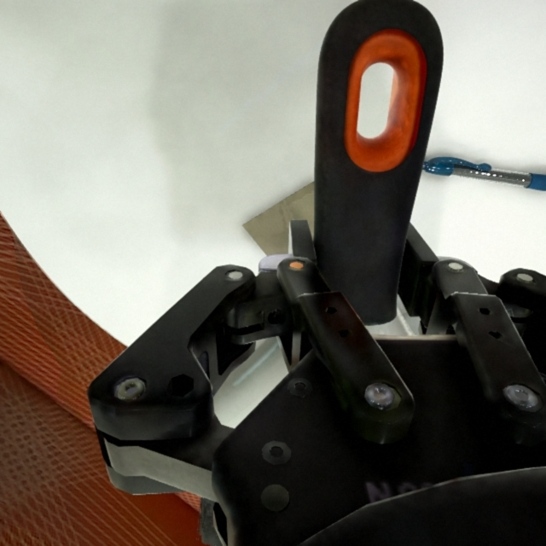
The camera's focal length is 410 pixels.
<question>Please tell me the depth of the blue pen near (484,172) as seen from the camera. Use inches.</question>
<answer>Approx. 11.9 inches.</answer>
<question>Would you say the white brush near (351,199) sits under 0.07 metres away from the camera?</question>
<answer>No.</answer>
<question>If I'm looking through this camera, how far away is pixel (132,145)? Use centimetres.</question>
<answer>Approx. 29.8 centimetres.</answer>
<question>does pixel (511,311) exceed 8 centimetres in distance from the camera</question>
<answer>Yes.</answer>
